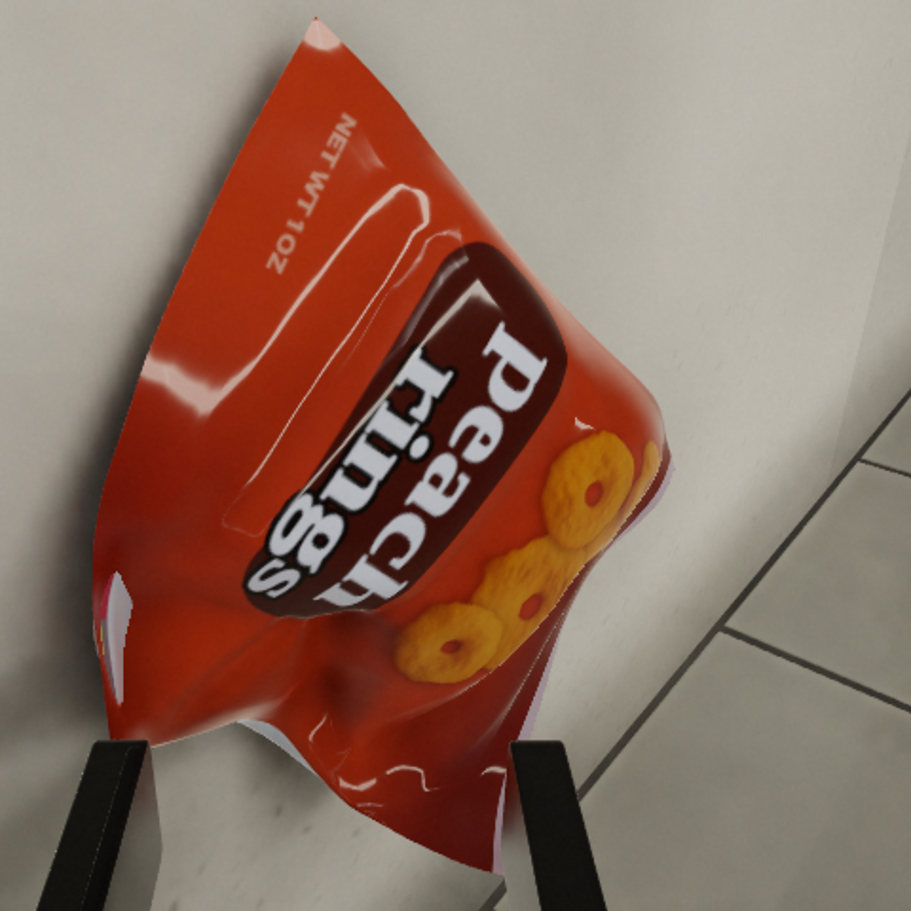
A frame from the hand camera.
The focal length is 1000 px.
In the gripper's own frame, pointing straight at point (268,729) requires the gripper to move down.
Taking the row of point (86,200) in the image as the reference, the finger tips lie below it.
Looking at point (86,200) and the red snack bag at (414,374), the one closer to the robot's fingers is the red snack bag at (414,374).
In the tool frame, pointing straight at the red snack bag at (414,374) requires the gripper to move up.
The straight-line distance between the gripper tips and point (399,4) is 140 millimetres.
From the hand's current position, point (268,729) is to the left.
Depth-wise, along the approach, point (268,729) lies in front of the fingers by 63 millimetres.
